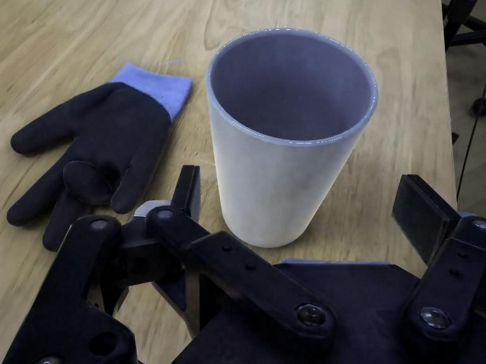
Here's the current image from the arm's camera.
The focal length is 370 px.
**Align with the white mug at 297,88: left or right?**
right

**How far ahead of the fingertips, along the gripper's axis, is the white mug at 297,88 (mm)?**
about 79 millimeters

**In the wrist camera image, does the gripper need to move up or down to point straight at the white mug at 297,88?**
up

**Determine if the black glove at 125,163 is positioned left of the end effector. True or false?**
true

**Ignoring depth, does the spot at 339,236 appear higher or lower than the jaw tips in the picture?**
lower

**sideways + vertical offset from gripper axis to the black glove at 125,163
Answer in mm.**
left 114 millimeters, down 42 millimeters

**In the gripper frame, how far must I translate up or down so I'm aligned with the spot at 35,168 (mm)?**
down 49 millimeters

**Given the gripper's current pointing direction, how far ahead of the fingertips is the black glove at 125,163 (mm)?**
about 111 millimeters

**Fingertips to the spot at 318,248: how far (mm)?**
about 115 millimeters

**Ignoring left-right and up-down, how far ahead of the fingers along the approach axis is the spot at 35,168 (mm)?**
about 118 millimeters

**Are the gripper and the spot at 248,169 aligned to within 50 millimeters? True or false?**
true

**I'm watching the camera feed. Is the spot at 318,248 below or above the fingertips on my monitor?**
below

